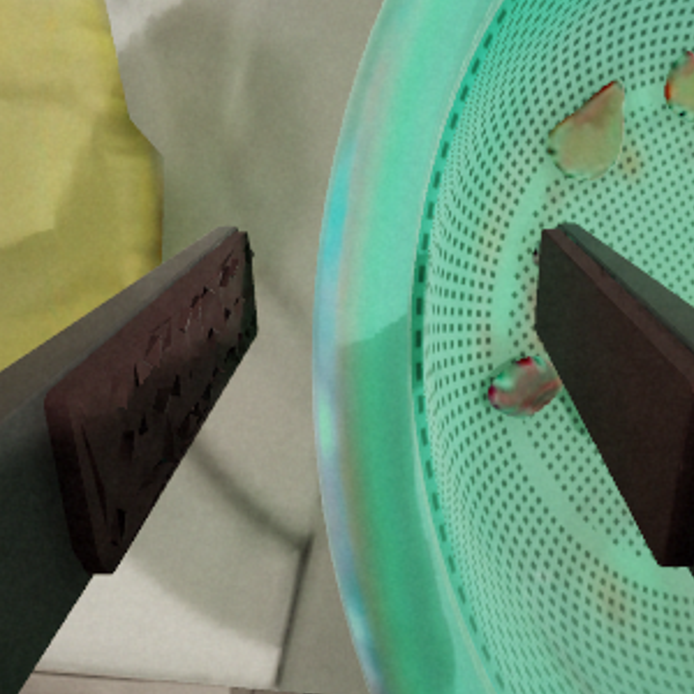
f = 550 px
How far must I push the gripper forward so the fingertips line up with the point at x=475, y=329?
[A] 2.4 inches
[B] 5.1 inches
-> A
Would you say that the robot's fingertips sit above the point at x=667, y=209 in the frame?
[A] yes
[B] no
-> B
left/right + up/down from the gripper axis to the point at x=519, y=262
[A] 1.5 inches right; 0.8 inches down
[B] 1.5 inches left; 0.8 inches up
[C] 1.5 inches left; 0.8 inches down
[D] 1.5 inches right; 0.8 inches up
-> A
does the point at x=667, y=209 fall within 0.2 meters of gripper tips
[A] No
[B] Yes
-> B
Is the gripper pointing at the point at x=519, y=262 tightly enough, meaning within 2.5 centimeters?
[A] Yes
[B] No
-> B
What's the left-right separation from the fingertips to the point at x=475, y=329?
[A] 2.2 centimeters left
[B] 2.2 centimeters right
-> B
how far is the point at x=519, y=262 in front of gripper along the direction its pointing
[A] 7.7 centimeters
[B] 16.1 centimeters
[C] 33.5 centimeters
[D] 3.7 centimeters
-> A
